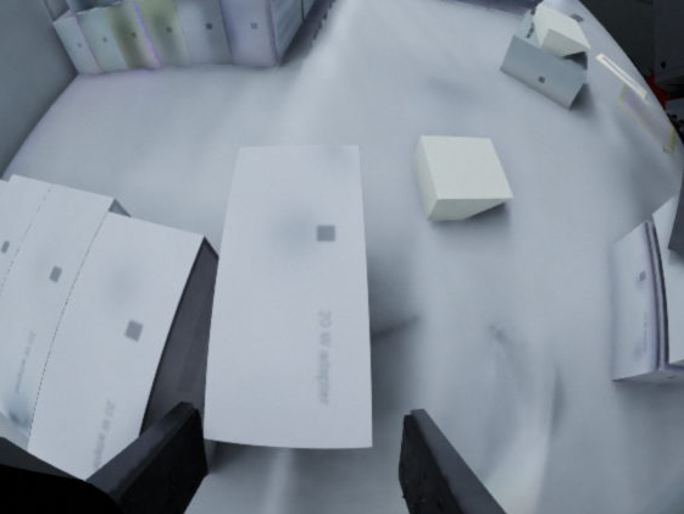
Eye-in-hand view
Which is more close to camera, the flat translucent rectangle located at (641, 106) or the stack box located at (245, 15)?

stack box

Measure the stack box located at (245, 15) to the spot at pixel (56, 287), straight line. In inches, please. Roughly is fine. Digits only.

9

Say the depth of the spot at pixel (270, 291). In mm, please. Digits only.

90

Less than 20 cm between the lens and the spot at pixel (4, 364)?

Yes.

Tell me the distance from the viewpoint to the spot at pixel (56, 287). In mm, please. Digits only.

85

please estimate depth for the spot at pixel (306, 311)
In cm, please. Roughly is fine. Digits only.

9

